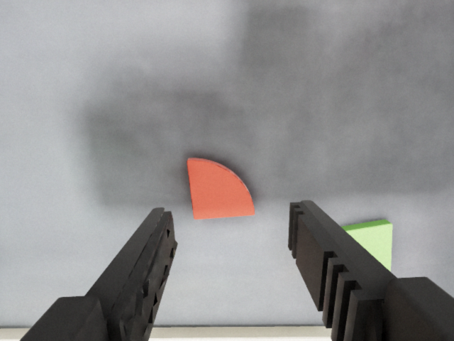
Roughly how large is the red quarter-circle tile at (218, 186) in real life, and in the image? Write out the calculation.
True size ~ 2.3 cm
Endpoints: (190, 189), (245, 184)
Size in pixels = sqrt((245 - 190)**2 + (189 - 184)**2) = 55 px
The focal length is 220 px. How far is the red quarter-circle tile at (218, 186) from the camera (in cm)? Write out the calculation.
Distance from the camera = focal length * true size / size in pixels = 220 * 2.3 / 55 = 9.2 cm
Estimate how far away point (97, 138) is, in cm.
8.9
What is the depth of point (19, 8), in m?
0.076
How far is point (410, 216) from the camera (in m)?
0.102
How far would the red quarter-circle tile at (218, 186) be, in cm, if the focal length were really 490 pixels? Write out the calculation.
Distance from the camera = focal length * true size / size in pixels = 490 * 2.3 / 55 = 20.5 cm
